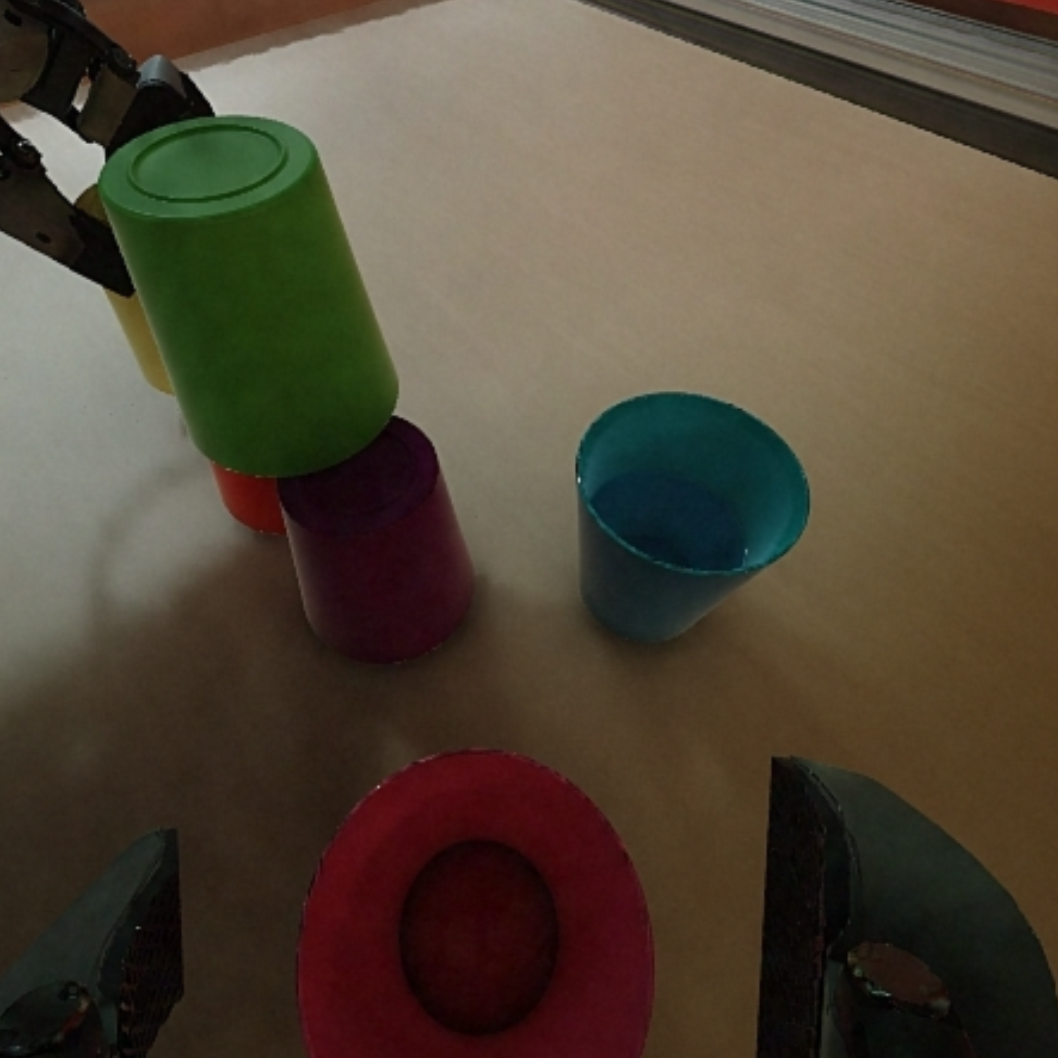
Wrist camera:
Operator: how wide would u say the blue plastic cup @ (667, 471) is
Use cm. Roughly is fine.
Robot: 9 cm
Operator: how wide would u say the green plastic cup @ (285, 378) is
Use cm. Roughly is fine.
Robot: 6 cm
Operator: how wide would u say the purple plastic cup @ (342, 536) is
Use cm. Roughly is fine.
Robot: 6 cm
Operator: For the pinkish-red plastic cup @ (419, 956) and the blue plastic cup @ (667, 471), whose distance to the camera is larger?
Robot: the blue plastic cup
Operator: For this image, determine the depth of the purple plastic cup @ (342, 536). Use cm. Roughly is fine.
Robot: 18 cm
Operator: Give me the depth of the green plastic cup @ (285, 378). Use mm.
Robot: 168 mm
